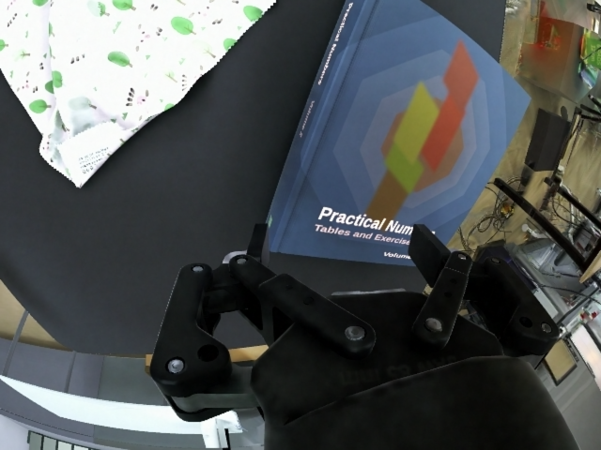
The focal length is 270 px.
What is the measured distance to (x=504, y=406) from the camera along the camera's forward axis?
0.03m

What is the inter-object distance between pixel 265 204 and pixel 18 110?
0.885 ft

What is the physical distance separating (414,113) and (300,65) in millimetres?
96

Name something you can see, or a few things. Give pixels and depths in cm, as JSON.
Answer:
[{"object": "blue book", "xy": [393, 144], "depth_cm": 20.1}]

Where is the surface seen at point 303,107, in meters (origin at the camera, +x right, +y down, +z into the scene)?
(0.003, -0.097, 0.212)

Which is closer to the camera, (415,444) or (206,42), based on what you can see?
(415,444)

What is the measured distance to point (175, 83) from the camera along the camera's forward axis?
0.17 m

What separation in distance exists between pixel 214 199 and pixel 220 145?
5.4cm

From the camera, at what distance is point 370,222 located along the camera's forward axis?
247 mm

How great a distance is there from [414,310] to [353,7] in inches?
7.27

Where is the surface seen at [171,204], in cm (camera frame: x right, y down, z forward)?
(-12.3, -1.9, 24.1)

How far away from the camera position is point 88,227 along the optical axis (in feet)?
0.76

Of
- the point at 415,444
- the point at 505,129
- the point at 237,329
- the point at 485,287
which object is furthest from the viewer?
the point at 237,329

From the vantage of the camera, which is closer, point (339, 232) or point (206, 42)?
point (206, 42)

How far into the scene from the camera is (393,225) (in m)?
0.26

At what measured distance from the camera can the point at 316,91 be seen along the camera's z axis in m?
0.18

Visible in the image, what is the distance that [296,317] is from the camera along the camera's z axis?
81 mm

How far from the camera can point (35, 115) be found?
0.471ft
